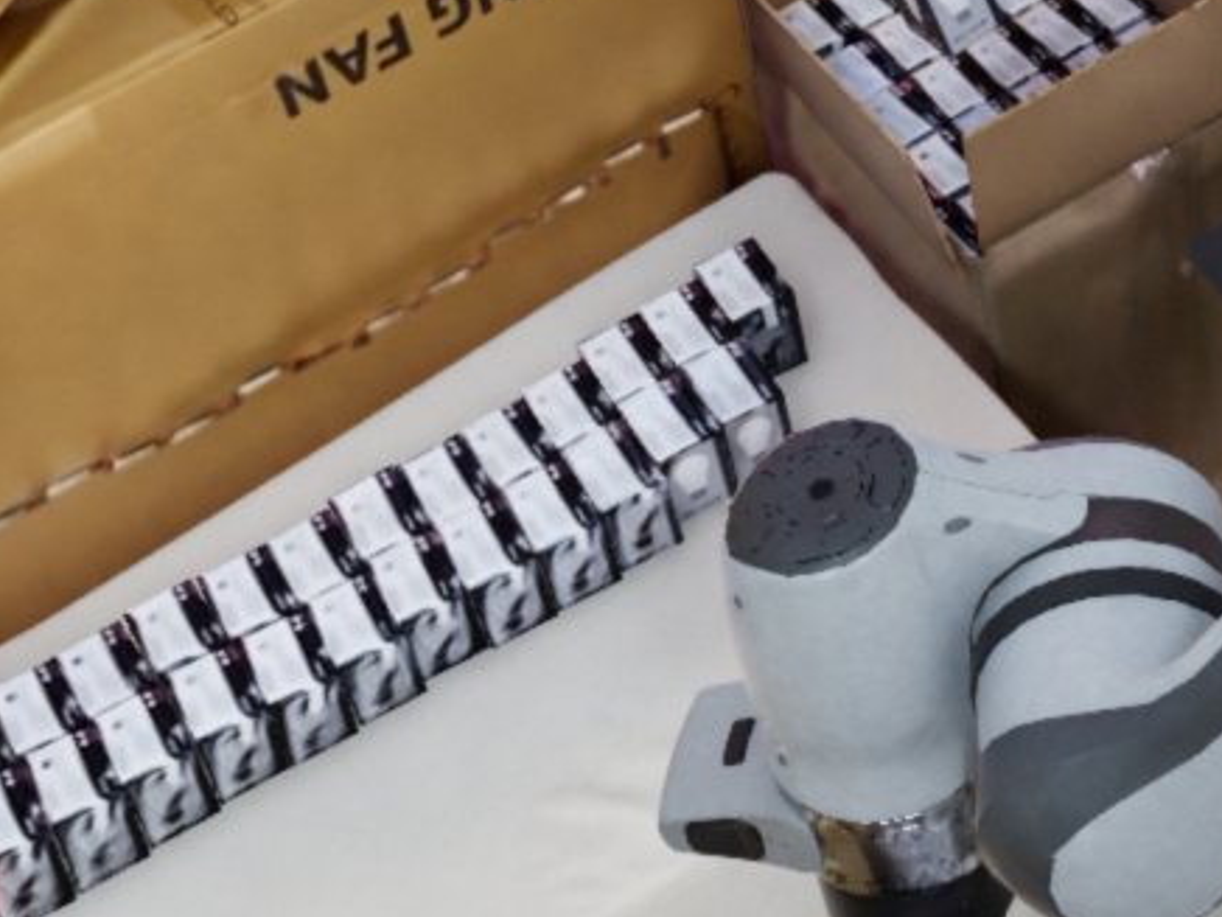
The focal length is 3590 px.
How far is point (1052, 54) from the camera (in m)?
2.262
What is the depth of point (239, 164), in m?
1.852
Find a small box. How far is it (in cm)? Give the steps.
Location: (222, 699)
Edges: (196, 659), (259, 784)
Size in the image = sqrt((259 - 196)^2 + (784 - 659)^2) = 140 px
True size ≈ 7.1 cm
Depth = focal length * true size / size in the image = 3590 * 7.1 / 140 = 182.1 cm
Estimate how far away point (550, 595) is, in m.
1.853
